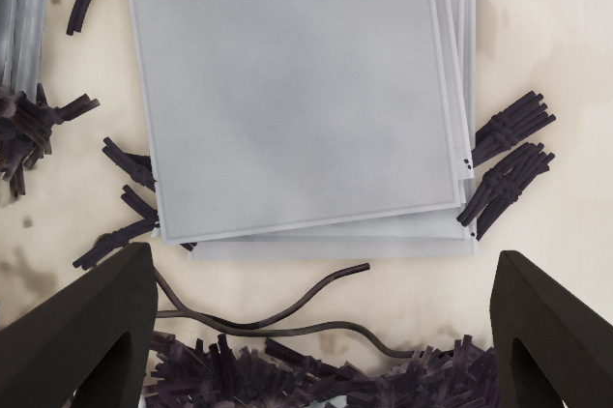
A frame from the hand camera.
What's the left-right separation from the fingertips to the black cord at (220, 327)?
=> left: 6.9 cm
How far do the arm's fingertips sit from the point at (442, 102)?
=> ~24.1 cm
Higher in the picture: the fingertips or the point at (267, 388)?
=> the fingertips
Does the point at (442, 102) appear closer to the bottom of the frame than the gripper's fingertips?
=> no
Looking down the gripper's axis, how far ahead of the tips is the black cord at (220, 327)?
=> ~17.3 cm
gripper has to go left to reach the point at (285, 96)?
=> yes
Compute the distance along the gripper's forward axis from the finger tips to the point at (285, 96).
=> ~22.1 cm
